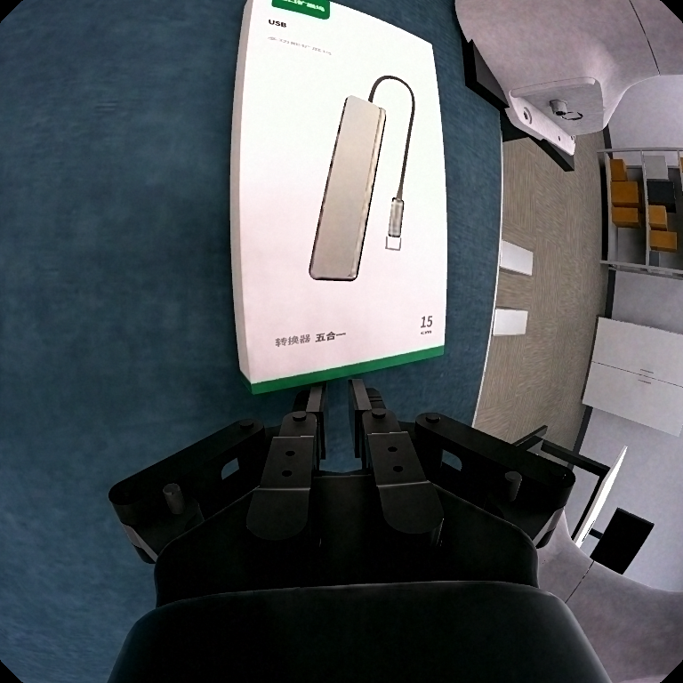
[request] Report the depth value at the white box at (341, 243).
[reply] about 13.4 cm
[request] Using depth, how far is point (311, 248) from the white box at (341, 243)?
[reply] about 1.5 cm
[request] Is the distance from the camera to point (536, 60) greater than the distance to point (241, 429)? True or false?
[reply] true
